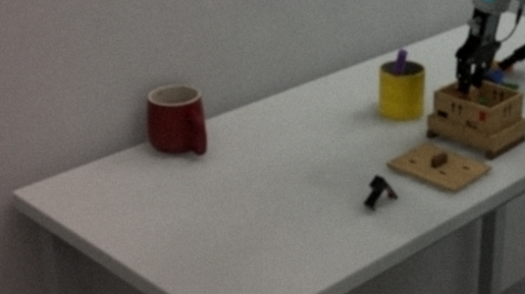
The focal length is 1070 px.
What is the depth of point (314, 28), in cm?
189.8
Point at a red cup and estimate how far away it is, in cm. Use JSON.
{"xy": [181, 112], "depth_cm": 159.6}
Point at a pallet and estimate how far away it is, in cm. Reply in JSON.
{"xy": [507, 136], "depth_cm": 164.5}
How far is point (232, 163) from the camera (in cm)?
160.5
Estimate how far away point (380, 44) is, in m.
2.045
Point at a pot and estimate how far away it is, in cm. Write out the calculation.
Location: (411, 93)
Edge pixels: (379, 89), (424, 91)
Span in the image = sqrt((424 - 379)**2 + (91 - 89)**2) = 45 px
Actual span ~ 7.5 cm
Distance from the camera = focal length * actual span / span in the image = 1070 * 7.5 / 45 = 178.3 cm
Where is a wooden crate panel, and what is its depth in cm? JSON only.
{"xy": [503, 117], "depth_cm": 163.7}
